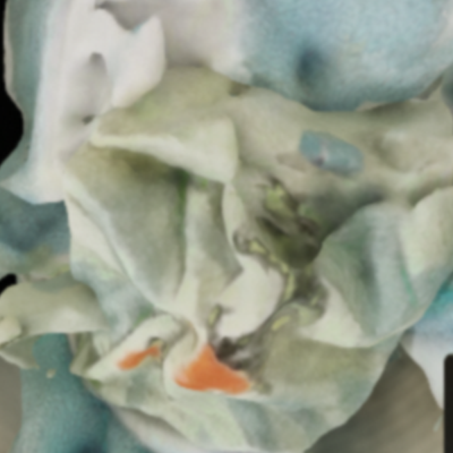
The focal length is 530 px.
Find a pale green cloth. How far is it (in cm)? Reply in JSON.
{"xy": [269, 226], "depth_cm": 22.3}
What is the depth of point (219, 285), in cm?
18.2
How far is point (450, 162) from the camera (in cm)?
21.0
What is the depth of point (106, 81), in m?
0.239
